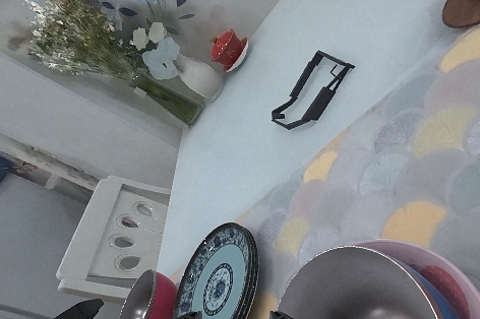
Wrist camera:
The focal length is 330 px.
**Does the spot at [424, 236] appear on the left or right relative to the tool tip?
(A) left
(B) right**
(B)

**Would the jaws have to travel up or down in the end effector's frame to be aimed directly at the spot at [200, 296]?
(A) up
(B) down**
(B)

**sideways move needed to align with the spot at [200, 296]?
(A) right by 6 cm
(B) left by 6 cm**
(B)

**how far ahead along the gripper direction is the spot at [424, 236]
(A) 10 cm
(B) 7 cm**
(A)

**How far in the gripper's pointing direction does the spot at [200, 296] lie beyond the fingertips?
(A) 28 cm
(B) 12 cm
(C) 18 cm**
(A)

